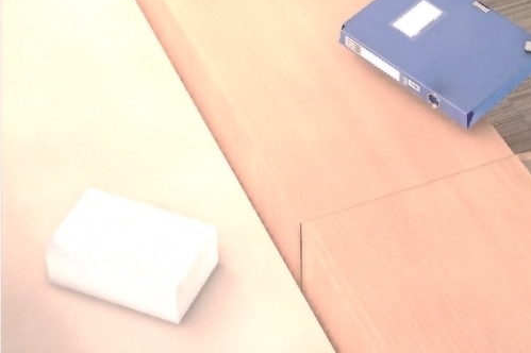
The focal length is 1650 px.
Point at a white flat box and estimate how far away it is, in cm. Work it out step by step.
Position in the image: (119, 264)
Opposite edges: (57, 229), (207, 278)
Size in the image = √((207 - 57)² + (278 - 229)²) = 158 px
True size ≈ 26.9 cm
Depth = focal length · true size / size in the image = 1650 · 26.9 / 158 = 280.9 cm
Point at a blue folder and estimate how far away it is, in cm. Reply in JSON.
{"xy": [442, 22], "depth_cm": 307.3}
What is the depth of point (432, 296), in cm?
266.5
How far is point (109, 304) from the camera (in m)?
2.82
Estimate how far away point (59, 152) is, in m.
3.11
